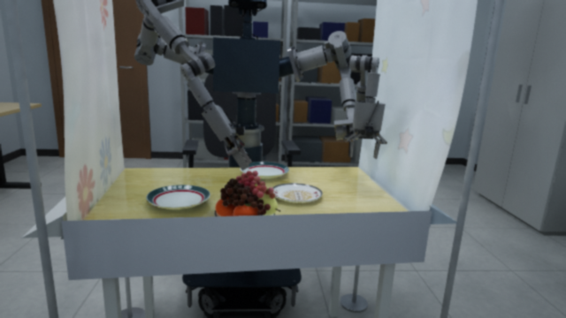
What's the camera depth reading for the green-rimmed plate at 195,194?
1.28 metres

Does the orange persimmon at 245,208 lie farther from the camera than the white sunburst plate at 299,193? Write 1 for yes and 0 for no.
0

For this image, is pixel 433,278 less than 1.7 metres away from the camera? Write 1 for yes and 0 for no.
0

How far is the white sunburst plate at 299,193 located from the orange persimmon at 245,208?
0.34 metres

Compute the depth of pixel 524,286 in camera coordinates.
2.16 metres

Does pixel 195,212 lie farther from the camera than pixel 271,122? Write 1 for yes and 0 for no.
0

Which one is less deep in the scene, pixel 229,87 or pixel 310,288?
Pixel 229,87

distance from camera to pixel 406,236?
1.13 metres

